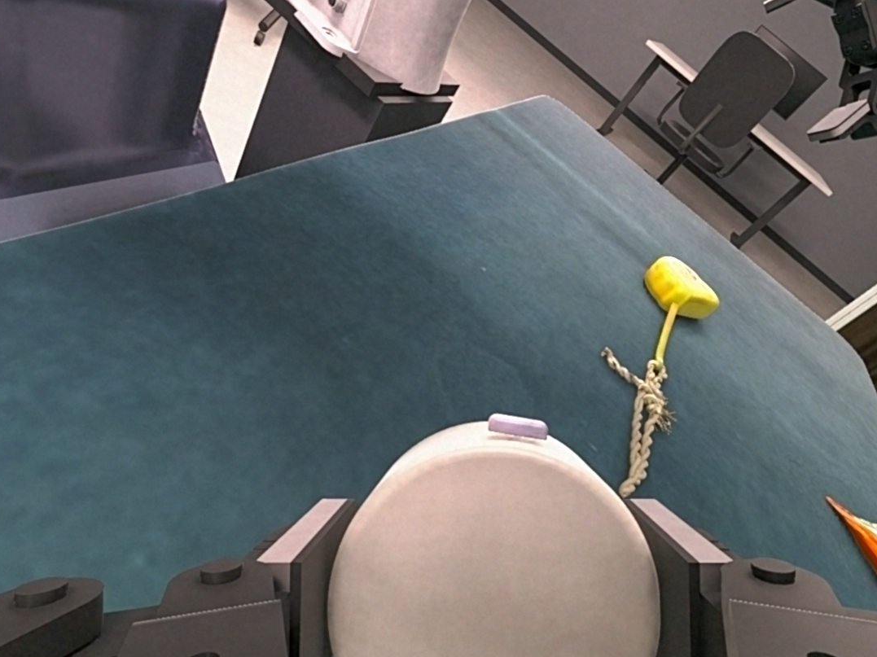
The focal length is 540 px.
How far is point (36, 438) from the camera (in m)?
0.187
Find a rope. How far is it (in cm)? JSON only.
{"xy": [637, 462], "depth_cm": 35.6}
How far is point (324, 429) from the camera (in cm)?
25.2
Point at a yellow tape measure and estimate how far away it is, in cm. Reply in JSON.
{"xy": [689, 294], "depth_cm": 55.5}
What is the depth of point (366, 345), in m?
0.303
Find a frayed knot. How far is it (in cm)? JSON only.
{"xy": [643, 386], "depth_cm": 42.7}
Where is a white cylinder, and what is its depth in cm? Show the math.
Location: (545, 602)
Edge pixels: (333, 564), (654, 564)
Size in the image = 654 - 333 = 321 px
Actual size ≈ 5.1 cm
Distance from the camera = focal length × actual size / size in the image = 540 × 5.1 / 321 = 8.6 cm
